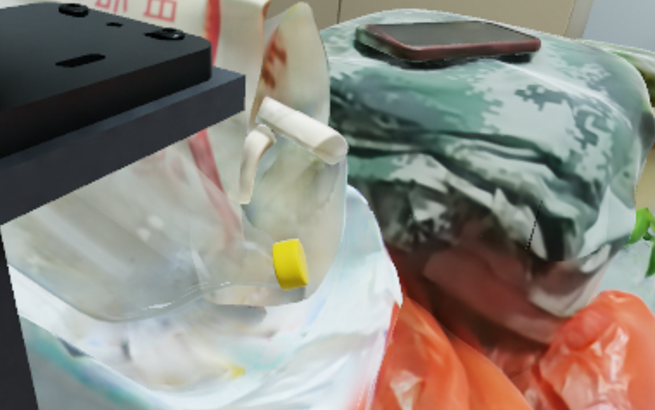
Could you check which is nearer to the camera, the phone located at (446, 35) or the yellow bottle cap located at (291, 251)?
It's the yellow bottle cap.

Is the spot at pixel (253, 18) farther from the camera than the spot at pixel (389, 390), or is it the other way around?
The spot at pixel (389, 390) is more distant.

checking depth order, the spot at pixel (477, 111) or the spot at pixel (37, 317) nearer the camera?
Should be the spot at pixel (37, 317).

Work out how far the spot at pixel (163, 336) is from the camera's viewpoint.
Depth: 39.7 cm.

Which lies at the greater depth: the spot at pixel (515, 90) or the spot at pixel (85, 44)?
The spot at pixel (515, 90) is more distant.

